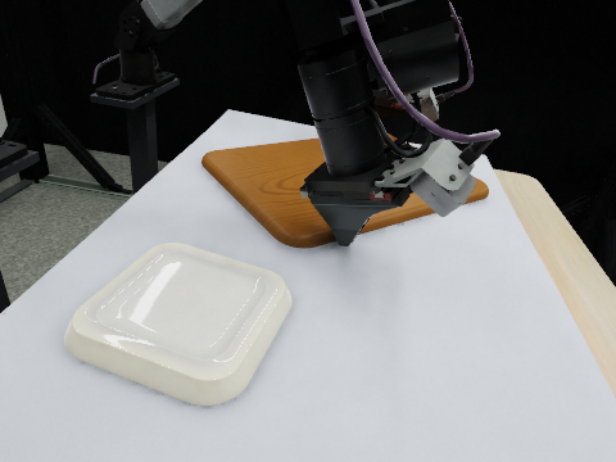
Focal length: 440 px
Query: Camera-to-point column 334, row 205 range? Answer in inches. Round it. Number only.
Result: 17
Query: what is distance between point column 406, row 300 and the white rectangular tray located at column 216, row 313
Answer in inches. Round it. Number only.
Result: 7
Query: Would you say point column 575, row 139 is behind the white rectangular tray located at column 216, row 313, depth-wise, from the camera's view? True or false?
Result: true
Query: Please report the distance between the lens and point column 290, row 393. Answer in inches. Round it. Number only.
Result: 13
